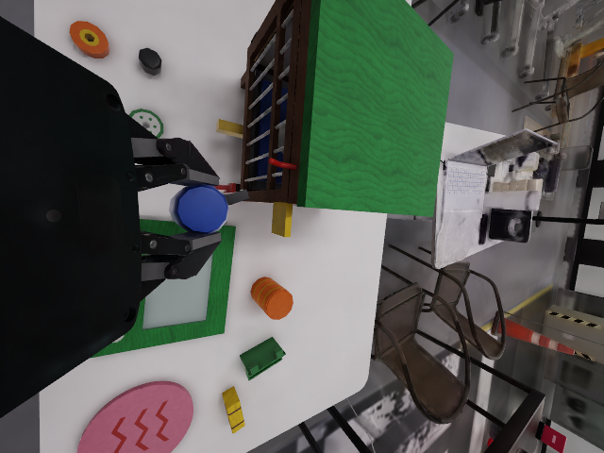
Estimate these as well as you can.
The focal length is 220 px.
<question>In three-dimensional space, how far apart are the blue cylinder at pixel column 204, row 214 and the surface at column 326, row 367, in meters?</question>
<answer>0.497 meters.</answer>
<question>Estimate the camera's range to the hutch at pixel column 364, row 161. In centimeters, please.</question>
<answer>18.7 centimeters.</answer>
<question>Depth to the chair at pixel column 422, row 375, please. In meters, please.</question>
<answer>1.248 meters.</answer>
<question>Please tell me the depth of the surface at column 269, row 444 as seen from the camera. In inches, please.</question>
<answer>55.6 inches.</answer>
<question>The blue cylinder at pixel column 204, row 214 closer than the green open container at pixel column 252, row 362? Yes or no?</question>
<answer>Yes.</answer>
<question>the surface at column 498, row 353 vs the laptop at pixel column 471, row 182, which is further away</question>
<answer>The surface at column 498, row 353.</answer>
